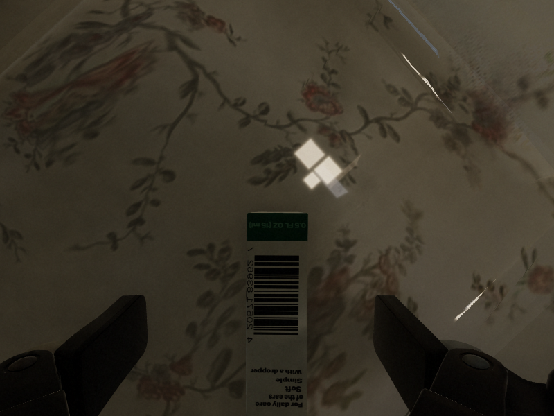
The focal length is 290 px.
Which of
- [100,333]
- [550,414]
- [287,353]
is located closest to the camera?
[550,414]

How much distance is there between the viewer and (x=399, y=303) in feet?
0.33

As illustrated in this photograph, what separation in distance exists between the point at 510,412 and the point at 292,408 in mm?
68

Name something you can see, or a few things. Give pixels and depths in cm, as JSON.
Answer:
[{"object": "small white box", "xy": [272, 255], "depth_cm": 10.4}]

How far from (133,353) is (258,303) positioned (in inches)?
1.79

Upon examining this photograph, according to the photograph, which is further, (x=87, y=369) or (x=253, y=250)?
(x=253, y=250)

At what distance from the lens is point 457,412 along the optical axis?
46 millimetres

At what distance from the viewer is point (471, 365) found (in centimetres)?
6.3

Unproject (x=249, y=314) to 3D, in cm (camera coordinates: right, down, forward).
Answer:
(-1.0, 3.8, 10.4)

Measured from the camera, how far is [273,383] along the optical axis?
0.10 m

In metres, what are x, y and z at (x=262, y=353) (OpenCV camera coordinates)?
(-0.005, 0.052, 0.104)

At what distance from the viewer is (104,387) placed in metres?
0.08

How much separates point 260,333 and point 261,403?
25 mm

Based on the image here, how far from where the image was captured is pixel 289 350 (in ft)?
0.34

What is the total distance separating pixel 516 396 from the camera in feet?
0.20

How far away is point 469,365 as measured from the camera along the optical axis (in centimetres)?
6.4

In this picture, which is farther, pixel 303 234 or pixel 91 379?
pixel 303 234
